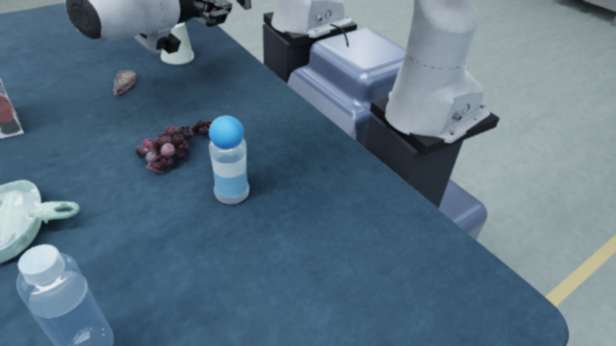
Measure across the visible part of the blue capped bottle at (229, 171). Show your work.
Actual size ≈ 5.0 cm
Edge pixels: (213, 172), (246, 170)
Size in the image = sqrt((246 - 213)^2 + (172 - 170)^2) = 33 px
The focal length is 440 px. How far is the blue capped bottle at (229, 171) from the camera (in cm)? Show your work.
Distance = focal length * actual size / size in the image = 440 * 5.0 / 33 = 66.7 cm
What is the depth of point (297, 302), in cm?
59.2
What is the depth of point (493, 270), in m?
0.648
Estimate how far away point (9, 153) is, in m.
0.783
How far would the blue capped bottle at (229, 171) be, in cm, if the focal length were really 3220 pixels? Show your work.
Distance = focal length * actual size / size in the image = 3220 * 5.0 / 33 = 487.9 cm
